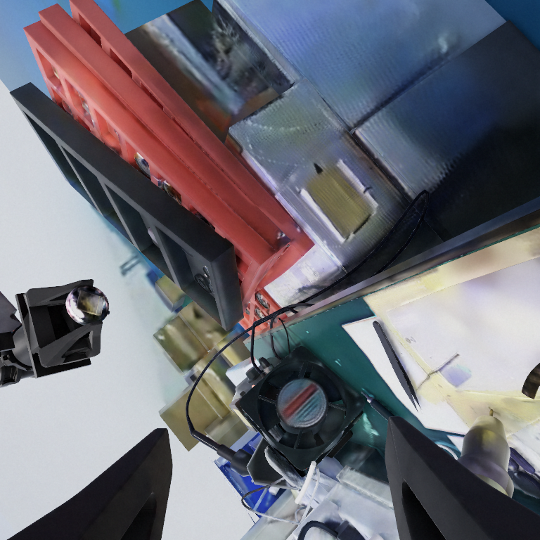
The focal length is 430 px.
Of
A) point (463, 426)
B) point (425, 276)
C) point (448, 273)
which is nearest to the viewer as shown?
point (448, 273)

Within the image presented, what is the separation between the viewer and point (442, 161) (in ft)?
2.296

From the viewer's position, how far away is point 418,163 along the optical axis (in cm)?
68.7

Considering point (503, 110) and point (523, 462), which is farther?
point (503, 110)

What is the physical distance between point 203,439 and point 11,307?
0.362 m

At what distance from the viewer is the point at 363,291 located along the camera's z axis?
38.8 cm

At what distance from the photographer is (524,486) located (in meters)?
0.364

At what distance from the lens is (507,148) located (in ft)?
2.439

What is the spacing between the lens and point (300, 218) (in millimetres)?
627

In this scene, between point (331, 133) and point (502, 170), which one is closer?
point (331, 133)

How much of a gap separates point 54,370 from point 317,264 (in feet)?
1.277

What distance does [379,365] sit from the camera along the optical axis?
452 millimetres

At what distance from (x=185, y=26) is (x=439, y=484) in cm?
84.2

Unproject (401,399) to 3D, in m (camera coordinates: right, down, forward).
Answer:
(0.141, 0.138, 0.460)

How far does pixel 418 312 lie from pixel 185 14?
0.696m

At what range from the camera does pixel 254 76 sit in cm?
75.6

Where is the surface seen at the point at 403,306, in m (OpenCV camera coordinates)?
(0.108, 0.029, 0.350)
